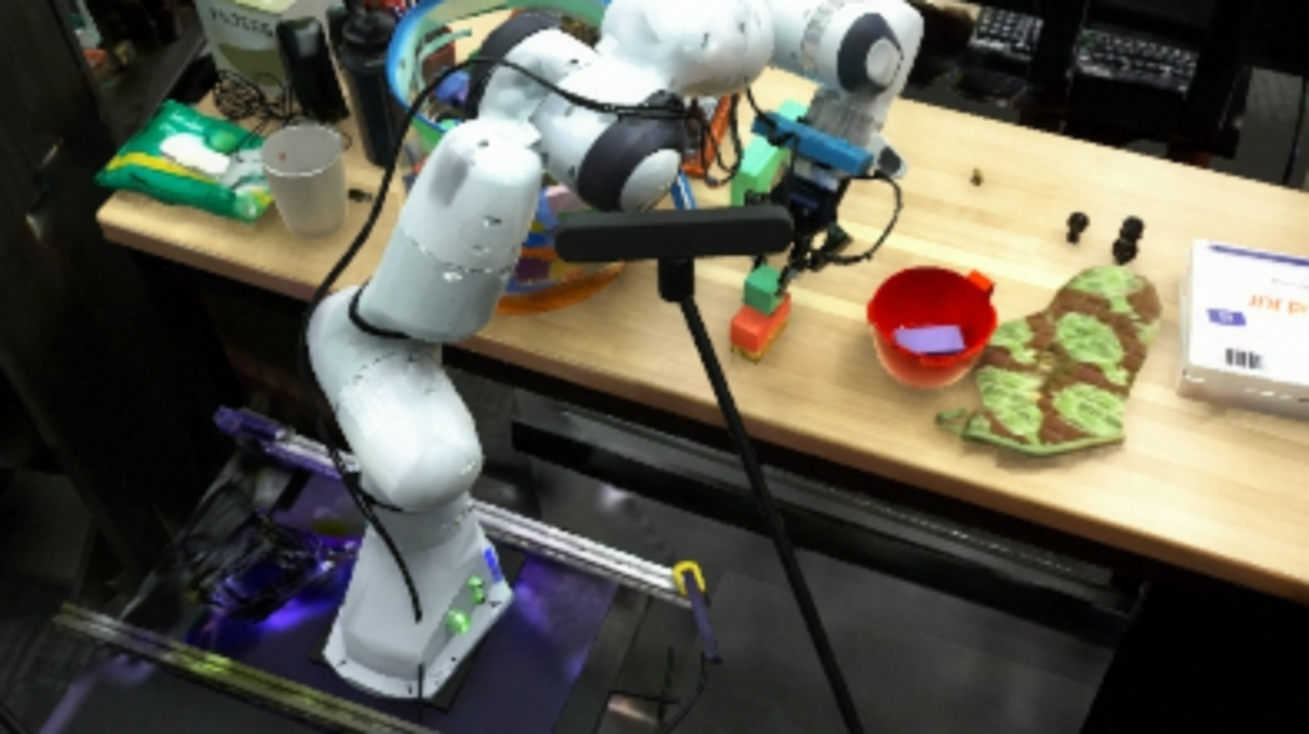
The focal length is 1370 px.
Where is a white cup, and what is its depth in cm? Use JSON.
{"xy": [300, 181], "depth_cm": 166.5}
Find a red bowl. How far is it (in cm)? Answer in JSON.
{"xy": [968, 300], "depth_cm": 159.4}
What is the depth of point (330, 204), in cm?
171.4
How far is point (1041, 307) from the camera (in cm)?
165.4
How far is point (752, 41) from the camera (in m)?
1.246
